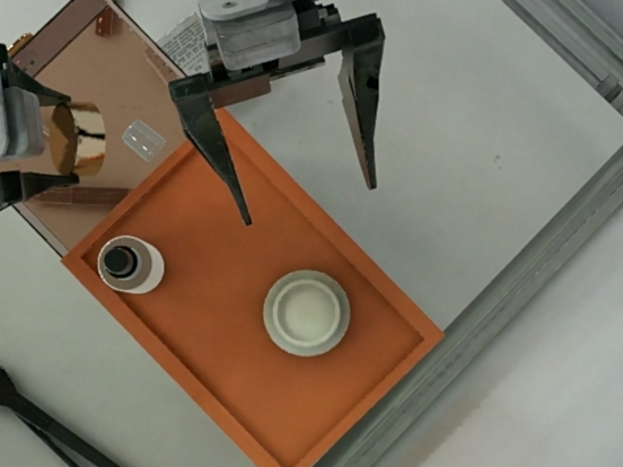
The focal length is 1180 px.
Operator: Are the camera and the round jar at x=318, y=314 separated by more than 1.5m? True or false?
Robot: False.
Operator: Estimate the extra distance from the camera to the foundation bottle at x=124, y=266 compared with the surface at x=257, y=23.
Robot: Just about 0.132m.
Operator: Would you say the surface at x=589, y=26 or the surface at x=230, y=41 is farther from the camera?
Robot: The surface at x=589, y=26 lies farther out.
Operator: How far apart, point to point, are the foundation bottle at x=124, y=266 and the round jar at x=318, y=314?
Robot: I get 0.142m.
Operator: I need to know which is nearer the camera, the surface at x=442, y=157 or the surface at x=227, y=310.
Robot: The surface at x=227, y=310 is closer.
